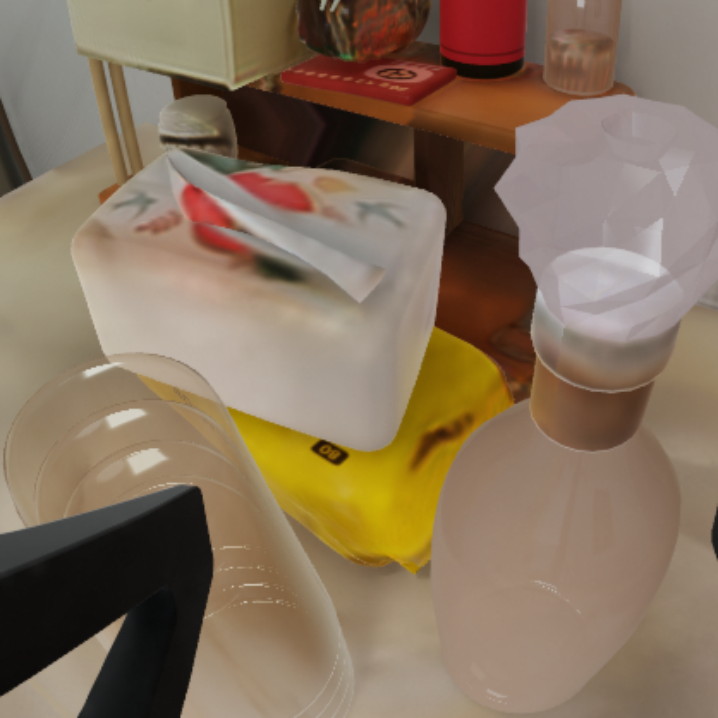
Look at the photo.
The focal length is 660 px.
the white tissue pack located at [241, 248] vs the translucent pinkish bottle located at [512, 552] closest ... The translucent pinkish bottle
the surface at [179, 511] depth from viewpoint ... 7.6 cm
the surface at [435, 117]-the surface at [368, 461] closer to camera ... The surface at [368, 461]
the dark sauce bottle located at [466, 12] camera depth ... 31.7 cm
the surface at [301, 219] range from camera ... 25.4 cm
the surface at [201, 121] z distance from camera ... 48.3 cm
